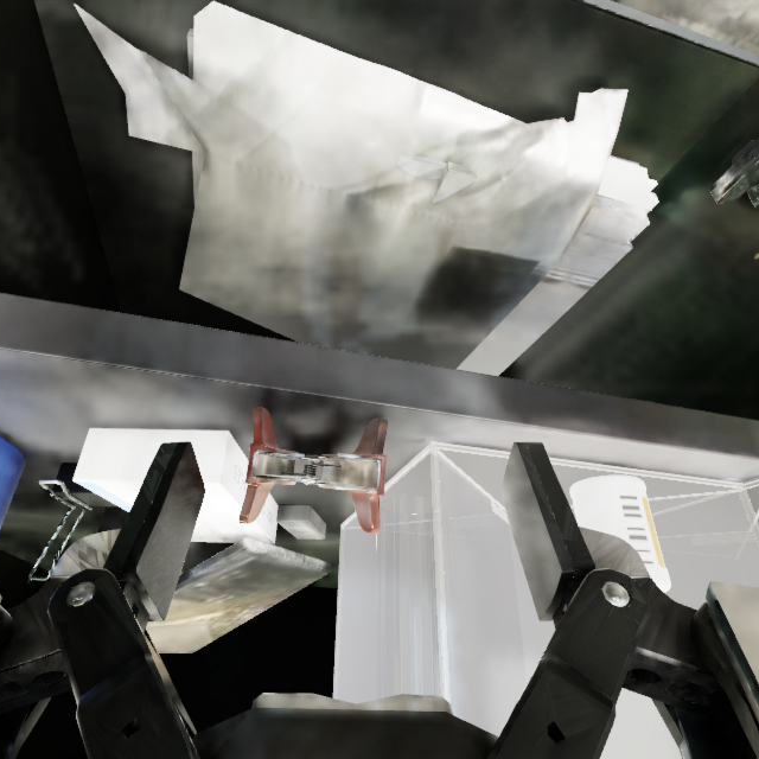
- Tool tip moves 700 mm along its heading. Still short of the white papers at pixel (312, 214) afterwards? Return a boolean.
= False
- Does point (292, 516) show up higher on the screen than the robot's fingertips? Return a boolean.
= False
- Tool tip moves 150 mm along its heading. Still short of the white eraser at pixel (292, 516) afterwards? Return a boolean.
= False
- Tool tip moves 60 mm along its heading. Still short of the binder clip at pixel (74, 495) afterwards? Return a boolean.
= False
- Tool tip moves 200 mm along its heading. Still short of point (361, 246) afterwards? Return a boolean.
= True
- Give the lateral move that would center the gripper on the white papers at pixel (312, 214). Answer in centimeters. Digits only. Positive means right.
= -4.4
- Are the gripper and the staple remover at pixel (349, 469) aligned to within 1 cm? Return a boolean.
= False
